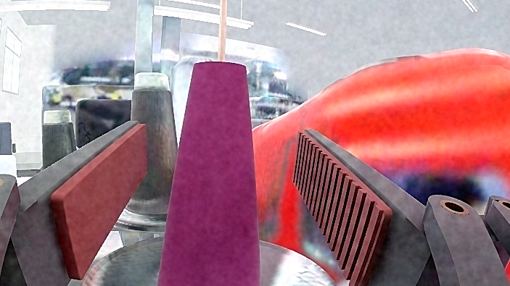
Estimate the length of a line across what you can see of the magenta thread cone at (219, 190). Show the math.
Real span ≈ 3.4 cm
Opposite edges: (171, 190), (256, 190)
Span in pixels = 256 − 171 = 85 px
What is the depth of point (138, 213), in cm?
22.9
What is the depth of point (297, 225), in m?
0.253
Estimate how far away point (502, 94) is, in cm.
9.8
